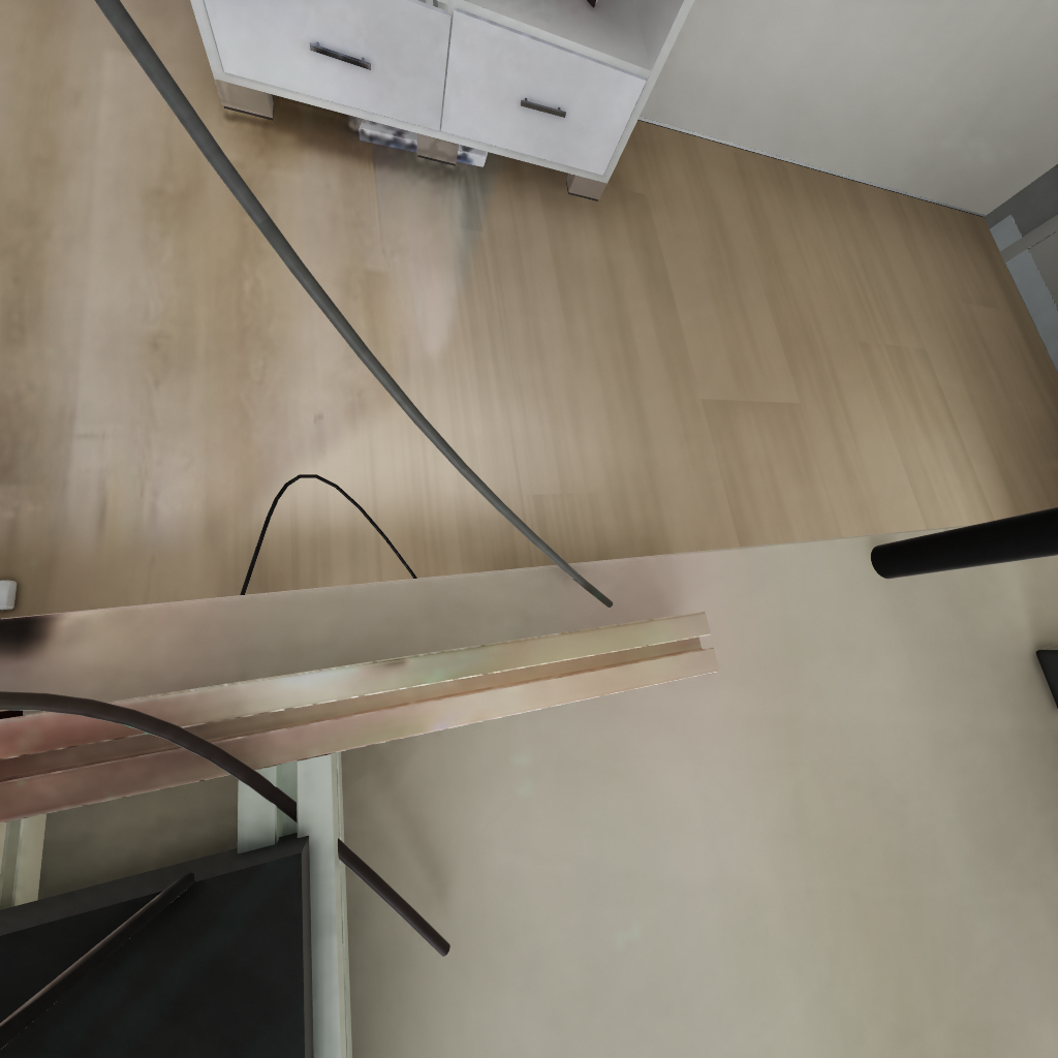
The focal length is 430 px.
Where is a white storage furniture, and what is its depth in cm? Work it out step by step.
Pixel: (496, 71)
Edges: (447, 68), (621, 133)
Size in the image = √((621 − 447)² + (133 − 68)²) = 186 px
Actual size ≈ 53.1 cm
Distance = focal length × actual size / size in the image = 430 × 53.1 / 186 = 122.8 cm
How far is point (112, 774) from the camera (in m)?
0.175
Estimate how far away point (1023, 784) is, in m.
0.376
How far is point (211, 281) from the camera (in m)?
1.022
